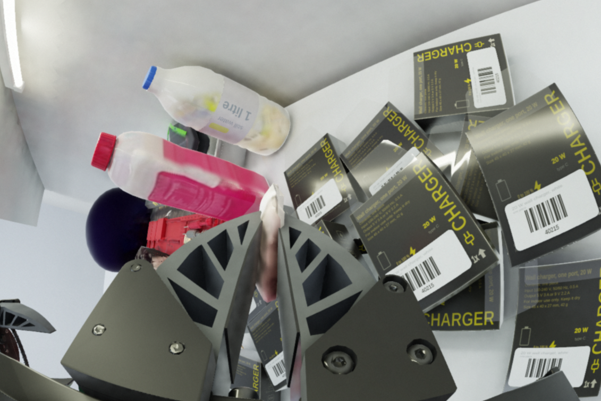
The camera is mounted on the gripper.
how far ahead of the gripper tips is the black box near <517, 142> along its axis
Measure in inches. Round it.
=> 1
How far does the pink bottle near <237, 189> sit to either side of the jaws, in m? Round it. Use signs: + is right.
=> -0.05
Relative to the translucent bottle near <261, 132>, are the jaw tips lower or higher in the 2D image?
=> lower
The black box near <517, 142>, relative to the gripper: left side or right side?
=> right
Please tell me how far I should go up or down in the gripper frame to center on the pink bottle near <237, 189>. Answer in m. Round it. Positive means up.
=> -0.07
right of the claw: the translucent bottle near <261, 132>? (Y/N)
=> N
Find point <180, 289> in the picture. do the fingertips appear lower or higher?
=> higher
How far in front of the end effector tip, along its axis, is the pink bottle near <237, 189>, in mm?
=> 208
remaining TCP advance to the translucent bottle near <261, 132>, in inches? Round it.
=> 10
